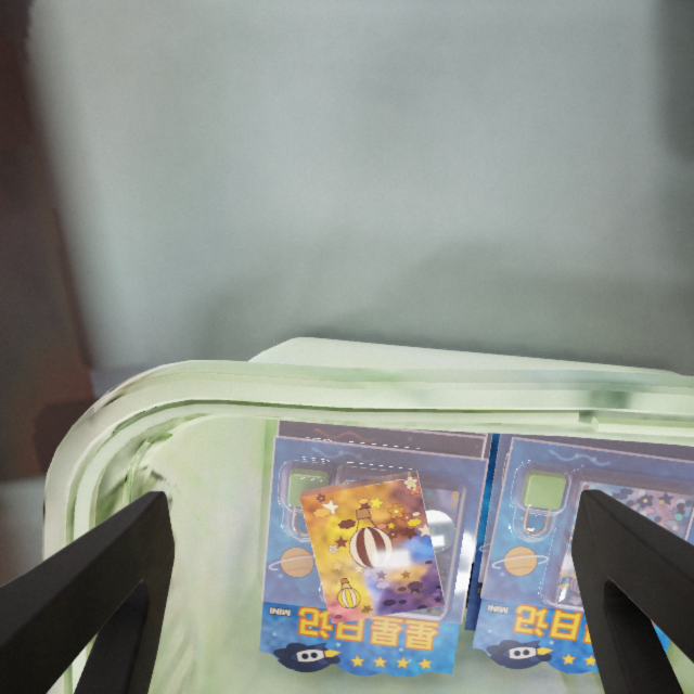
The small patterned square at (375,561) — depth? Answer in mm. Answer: Estimated at 302 millimeters.
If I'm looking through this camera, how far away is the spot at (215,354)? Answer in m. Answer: Close to 0.380 meters.
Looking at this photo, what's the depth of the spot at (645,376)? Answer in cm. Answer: Approximately 19.1 centimeters.
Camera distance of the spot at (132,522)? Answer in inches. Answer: Maybe 3.8 inches.
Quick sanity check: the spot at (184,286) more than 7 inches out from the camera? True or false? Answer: true
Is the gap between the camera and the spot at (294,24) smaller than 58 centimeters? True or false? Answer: true
